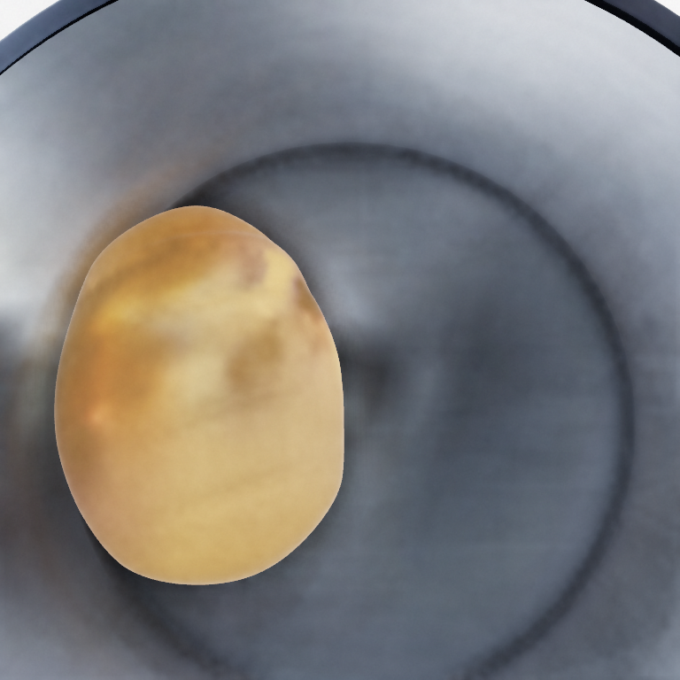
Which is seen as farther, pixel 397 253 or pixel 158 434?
pixel 397 253

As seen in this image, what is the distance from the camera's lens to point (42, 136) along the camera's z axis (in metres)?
0.120

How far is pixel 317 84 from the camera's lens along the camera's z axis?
0.146m

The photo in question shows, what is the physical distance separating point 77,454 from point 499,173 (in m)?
0.121

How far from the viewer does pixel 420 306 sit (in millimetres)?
188

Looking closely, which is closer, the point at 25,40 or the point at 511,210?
the point at 25,40

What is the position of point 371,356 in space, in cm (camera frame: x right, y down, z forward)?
(0.8, 0.4, 18.8)

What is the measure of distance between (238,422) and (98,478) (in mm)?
33

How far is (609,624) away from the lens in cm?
16.6

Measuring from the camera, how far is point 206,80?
133 mm

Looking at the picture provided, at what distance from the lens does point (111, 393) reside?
0.489 feet

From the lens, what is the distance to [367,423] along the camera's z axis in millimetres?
188

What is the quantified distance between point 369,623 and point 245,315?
9.4 centimetres

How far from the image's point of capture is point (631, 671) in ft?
0.492

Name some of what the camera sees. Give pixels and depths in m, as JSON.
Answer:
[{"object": "brown food", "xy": [209, 367], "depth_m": 0.148}]

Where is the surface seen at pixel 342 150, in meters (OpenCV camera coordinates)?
(0.001, -0.050, 0.187)

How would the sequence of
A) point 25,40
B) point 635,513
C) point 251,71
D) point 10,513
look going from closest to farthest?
1. point 25,40
2. point 251,71
3. point 10,513
4. point 635,513

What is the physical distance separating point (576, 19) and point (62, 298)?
12.6 cm
